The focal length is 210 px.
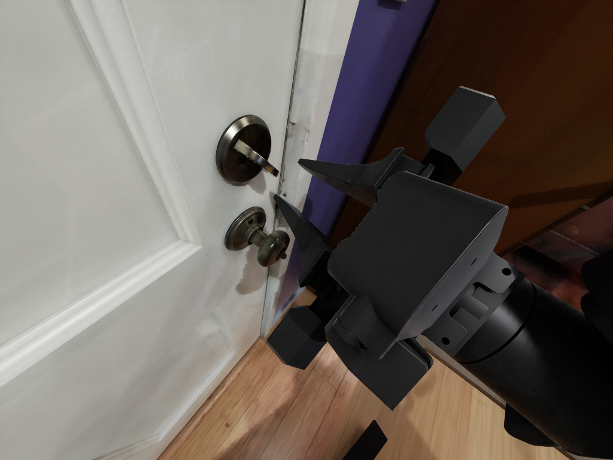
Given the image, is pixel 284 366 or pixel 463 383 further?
pixel 463 383

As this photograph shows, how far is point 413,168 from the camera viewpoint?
0.118 metres

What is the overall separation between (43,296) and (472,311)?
0.256 metres

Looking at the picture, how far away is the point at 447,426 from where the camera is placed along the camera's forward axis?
931 mm

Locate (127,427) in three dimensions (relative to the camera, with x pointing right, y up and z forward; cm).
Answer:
(-32.9, -36.2, 37.8)

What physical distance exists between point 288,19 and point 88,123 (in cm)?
14.4

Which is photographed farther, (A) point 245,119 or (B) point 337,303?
(A) point 245,119

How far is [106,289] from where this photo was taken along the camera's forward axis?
17.0 centimetres

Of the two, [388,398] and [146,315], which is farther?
[146,315]

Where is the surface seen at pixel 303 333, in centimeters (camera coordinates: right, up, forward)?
(-0.2, -5.9, 11.7)

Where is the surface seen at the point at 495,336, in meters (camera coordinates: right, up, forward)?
(0.082, -0.046, 0.090)

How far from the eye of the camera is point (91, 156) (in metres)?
0.117

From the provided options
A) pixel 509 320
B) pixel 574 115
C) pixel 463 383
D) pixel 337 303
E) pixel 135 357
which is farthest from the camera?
pixel 463 383

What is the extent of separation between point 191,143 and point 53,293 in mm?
141

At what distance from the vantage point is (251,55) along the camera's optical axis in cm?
14.1

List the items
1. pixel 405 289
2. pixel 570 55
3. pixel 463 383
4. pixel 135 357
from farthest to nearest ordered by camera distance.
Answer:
1. pixel 463 383
2. pixel 570 55
3. pixel 135 357
4. pixel 405 289

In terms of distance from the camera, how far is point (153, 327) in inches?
9.24

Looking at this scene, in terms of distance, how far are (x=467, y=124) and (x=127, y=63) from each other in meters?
0.168

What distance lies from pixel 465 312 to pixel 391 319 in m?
0.064

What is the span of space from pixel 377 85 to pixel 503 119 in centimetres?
31.9

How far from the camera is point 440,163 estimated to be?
0.420 feet

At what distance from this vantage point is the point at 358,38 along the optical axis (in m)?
0.231

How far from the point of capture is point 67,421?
0.683 ft
